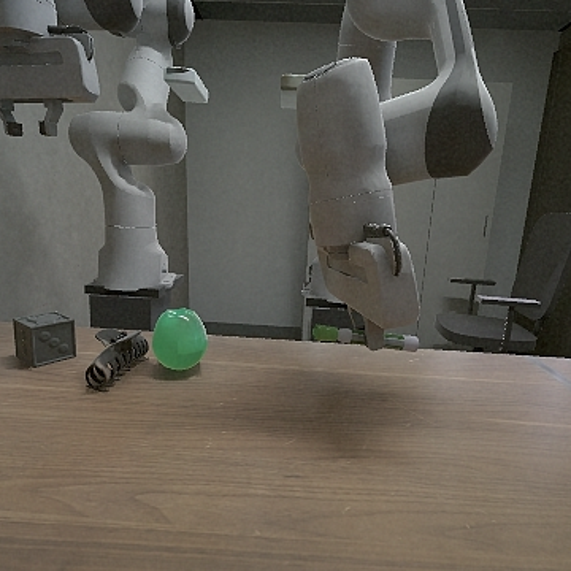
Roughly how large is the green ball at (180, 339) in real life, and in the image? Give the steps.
True span ≈ 7.5 cm
Opposite edges: (180, 309), (180, 369)
Apparent span = 369 - 309 = 60 px
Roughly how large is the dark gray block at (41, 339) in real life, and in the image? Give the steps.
True span ≈ 7.6 cm
Opposite edges: (14, 344), (75, 334)
Apparent span = sqrt((75 - 14)^2 + (344 - 334)^2) = 62 px
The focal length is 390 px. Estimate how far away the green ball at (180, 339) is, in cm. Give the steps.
Distance from the camera = focal length * true span / apparent span = 390 * 7.5 / 60 = 48.8 cm
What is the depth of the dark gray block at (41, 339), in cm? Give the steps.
Distance from the camera = focal length * true span / apparent span = 390 * 7.6 / 62 = 47.8 cm
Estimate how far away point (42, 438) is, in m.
0.345
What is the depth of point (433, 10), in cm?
43.2
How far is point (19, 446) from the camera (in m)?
0.333
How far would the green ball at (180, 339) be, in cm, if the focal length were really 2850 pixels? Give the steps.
Distance from the camera = focal length * true span / apparent span = 2850 * 7.5 / 60 = 356.2 cm
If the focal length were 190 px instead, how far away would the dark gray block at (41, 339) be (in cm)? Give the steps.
Distance from the camera = focal length * true span / apparent span = 190 * 7.6 / 62 = 23.3 cm
